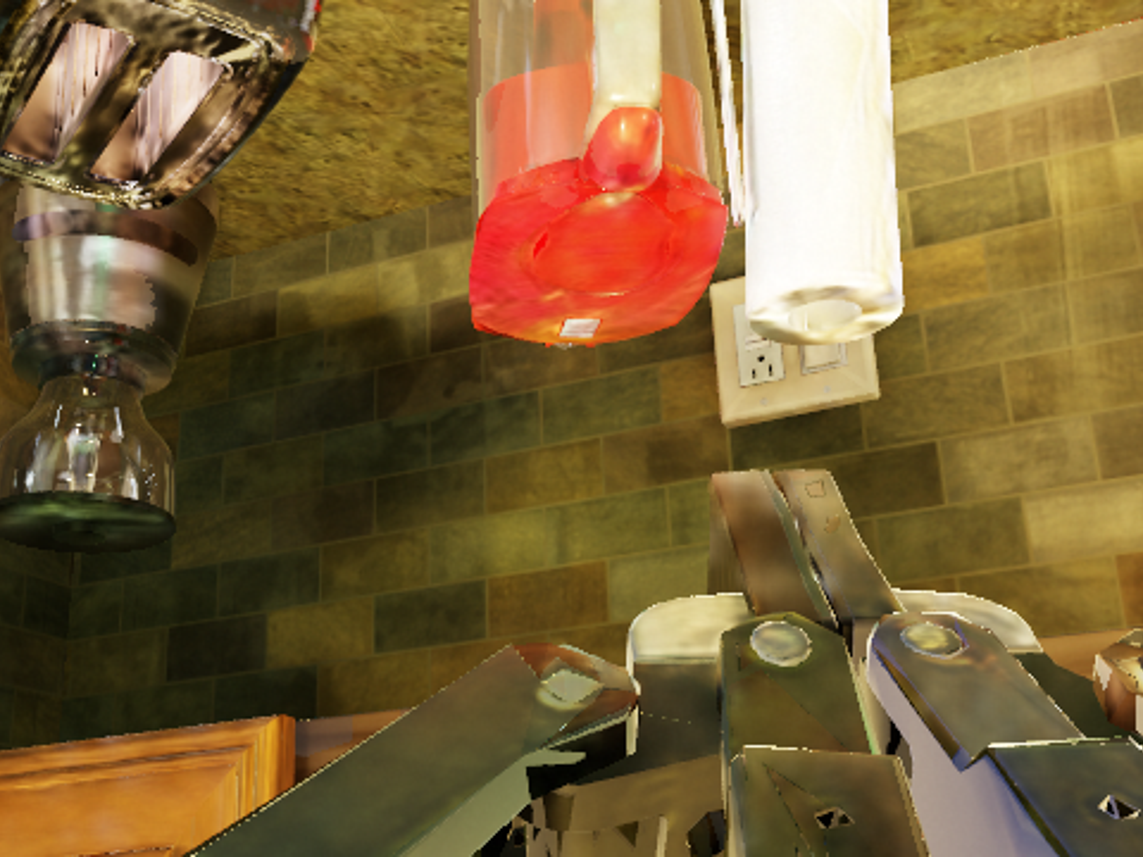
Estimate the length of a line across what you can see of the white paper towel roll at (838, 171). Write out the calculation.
Real size ≈ 8.4 cm
Endpoints: (745, 173), (894, 170)
Apparent size = √((894 − 745)² + (173 − 170)²) = 149 px
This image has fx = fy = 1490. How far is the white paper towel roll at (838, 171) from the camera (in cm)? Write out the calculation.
Depth = focal length × real size ÷ apparent size = 1490 × 8.4 ÷ 149 = 84.0 cm
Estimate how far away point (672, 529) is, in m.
1.09
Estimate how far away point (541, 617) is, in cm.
110.8
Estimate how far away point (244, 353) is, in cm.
130.7
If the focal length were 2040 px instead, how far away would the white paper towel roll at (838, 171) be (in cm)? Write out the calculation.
Depth = focal length × real size ÷ apparent size = 2040 × 8.4 ÷ 149 = 115.0 cm
